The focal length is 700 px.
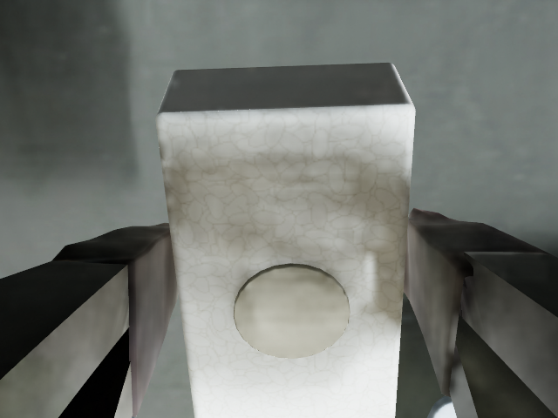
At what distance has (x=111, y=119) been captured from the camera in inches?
8.45

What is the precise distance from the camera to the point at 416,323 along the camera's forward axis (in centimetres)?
25.6

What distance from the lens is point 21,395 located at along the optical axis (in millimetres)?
62

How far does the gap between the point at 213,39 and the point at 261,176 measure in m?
0.11

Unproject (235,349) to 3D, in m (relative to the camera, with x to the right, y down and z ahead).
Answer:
(-0.007, 0.024, 0.117)

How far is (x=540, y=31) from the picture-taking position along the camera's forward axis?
0.661ft

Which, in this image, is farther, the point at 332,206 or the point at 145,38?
the point at 145,38

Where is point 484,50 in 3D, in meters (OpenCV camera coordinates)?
(0.060, -0.047, 0.204)

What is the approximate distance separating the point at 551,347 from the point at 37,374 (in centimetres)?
5.0

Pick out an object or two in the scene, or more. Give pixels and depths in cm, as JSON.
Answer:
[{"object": "white block", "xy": [298, 161], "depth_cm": 9.9}]

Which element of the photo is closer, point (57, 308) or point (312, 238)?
point (57, 308)

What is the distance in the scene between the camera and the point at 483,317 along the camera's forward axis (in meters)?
0.09

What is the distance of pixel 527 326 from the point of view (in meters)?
0.07

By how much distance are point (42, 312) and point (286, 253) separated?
42 mm

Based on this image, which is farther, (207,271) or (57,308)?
(207,271)

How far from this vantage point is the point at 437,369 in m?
0.11

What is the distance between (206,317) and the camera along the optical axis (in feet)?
0.37

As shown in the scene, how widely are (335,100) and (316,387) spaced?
5.2 cm
